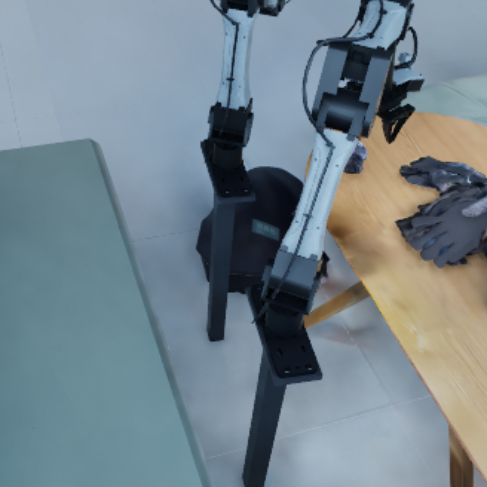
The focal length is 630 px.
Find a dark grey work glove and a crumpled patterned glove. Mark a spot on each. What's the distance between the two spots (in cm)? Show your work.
Dark grey work glove: pixel (463, 238), depth ~ 119.6 cm
Crumpled patterned glove: pixel (461, 174), depth ~ 136.0 cm
Offset across the image ~ 16.2 cm
Depth offset = 136.0 - 119.6 = 16.4 cm
Total distance = sqrt(offset across the image**2 + depth offset**2) = sqrt(16.2**2 + 16.4**2) = 23.1 cm
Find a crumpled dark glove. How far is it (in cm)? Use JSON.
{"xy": [434, 211], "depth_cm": 124.7}
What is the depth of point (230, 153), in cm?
131.8
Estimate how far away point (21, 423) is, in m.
1.131
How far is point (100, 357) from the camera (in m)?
1.238
